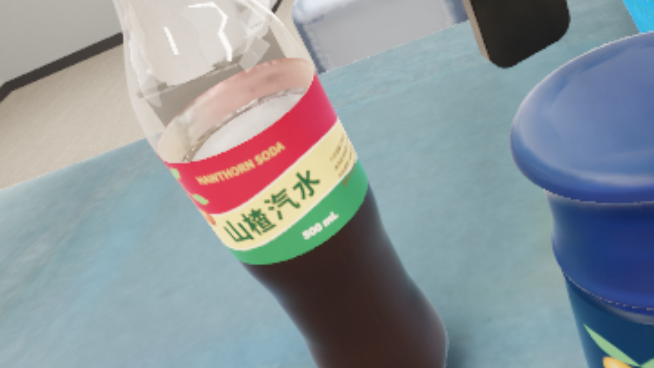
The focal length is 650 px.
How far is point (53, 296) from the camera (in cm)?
53.0
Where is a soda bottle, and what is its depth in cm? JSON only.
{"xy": [381, 354], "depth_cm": 27.2}
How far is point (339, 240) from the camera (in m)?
0.237
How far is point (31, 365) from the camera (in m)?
0.465
